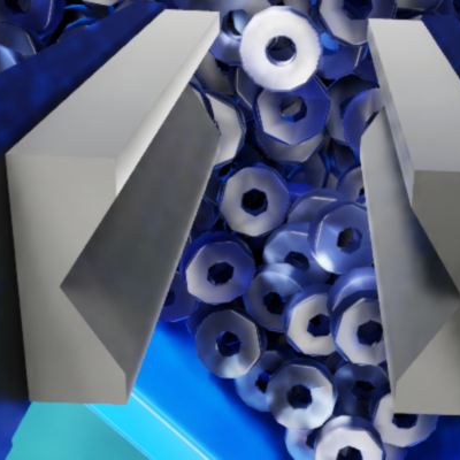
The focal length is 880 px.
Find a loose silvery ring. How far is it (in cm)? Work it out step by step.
Pixel: (308, 38)
Endpoints: (262, 86), (300, 10)
Span in the image = sqrt((300 - 262)**2 + (86 - 10)**2) = 85 px
True span ~ 1.5 cm
Distance = focal length * true span / span in the image = 880 * 1.5 / 85 = 15.5 cm
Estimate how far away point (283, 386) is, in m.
0.182
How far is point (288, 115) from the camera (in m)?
0.171
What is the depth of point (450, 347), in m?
0.067
